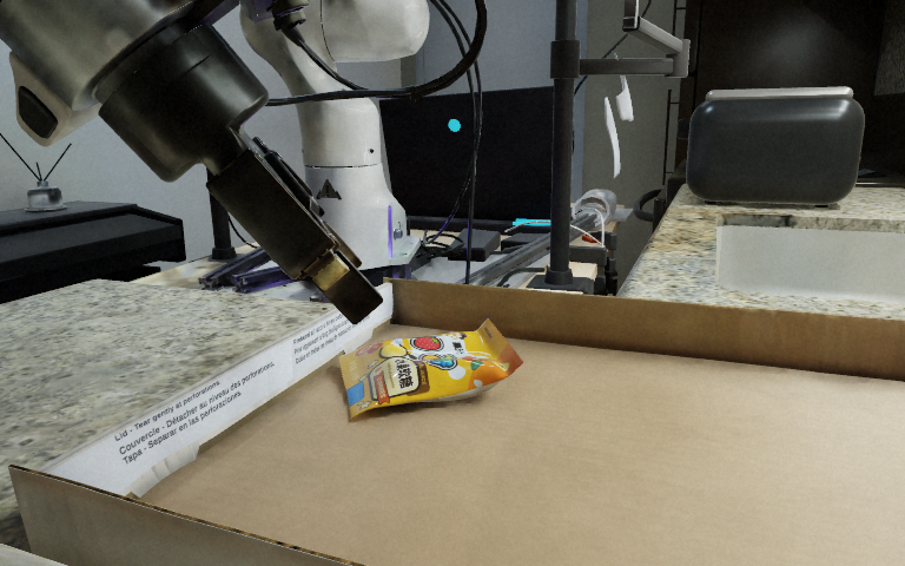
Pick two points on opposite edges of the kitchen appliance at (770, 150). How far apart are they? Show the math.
Physical size ≈ 20.4 cm
Edge pixels: (769, 88), (772, 202)
Size in the image = sqrt((772 - 769)^2 + (202 - 88)^2) = 114 px
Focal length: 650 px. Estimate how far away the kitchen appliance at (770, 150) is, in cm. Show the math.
Depth = focal length * physical size / size in the image = 650 * 20.4 / 114 = 116.3 cm
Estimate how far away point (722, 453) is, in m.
0.33
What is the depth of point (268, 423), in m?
0.37
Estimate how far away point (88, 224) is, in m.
1.73
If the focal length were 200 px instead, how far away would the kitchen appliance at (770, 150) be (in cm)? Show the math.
Depth = focal length * physical size / size in the image = 200 * 20.4 / 114 = 35.8 cm
